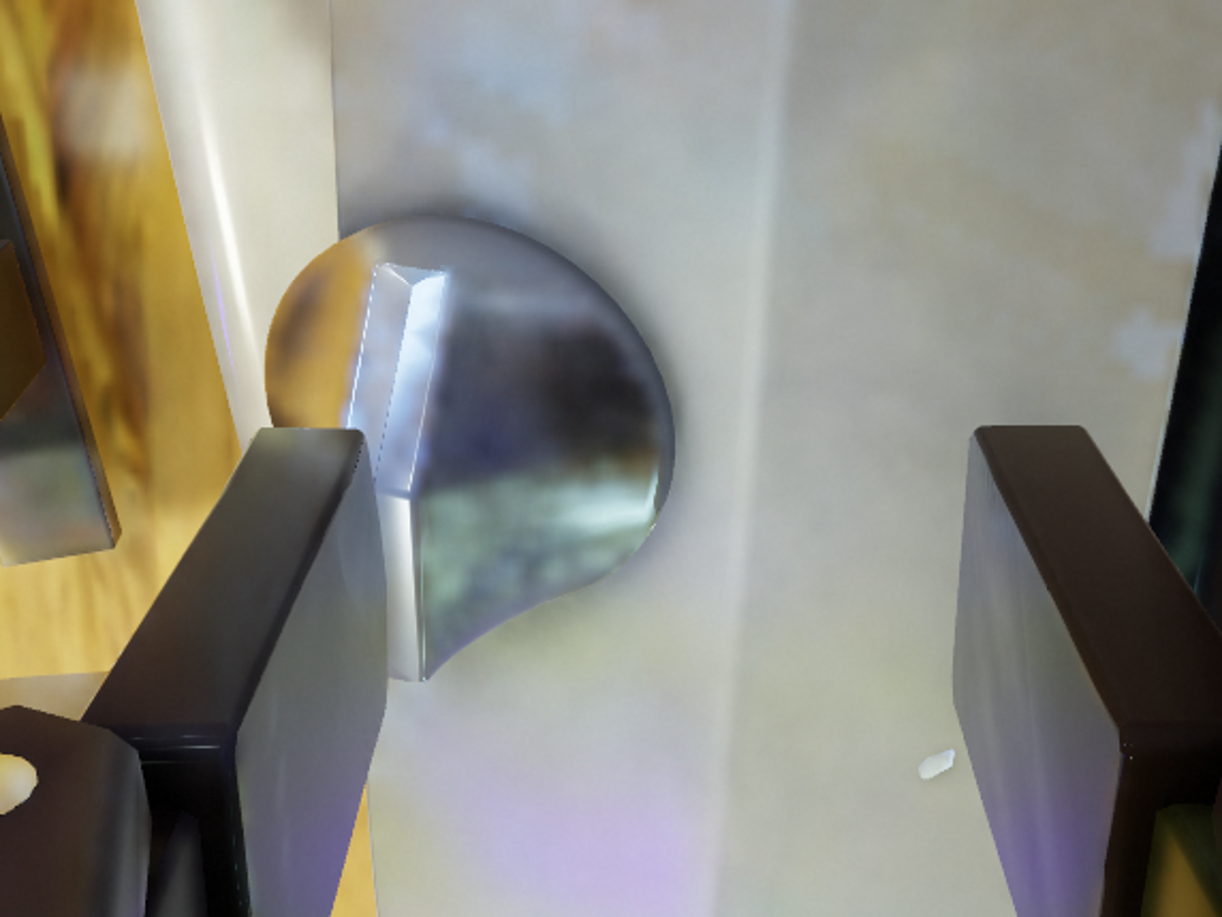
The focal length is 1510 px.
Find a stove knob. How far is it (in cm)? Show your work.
Location: (507, 520)
Opposite edges: (384, 222), (560, 600)
Apparent size = √((560 - 384)² + (600 - 222)²) = 417 px
Real size ≈ 4.8 cm
Distance = focal length · real size / apparent size = 1510 · 4.8 / 417 = 17.4 cm
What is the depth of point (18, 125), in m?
1.018
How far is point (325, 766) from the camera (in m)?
0.083
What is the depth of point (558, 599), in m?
0.185
